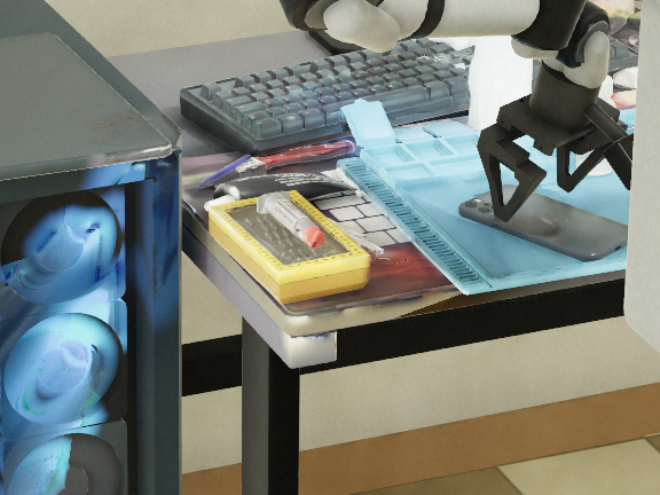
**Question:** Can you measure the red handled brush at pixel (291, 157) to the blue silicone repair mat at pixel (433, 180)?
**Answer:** around 0.14 meters

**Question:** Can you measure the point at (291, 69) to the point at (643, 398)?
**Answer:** around 1.13 meters

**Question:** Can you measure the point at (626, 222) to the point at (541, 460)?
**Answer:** around 1.20 meters

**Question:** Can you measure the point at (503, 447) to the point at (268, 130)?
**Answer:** around 1.13 meters

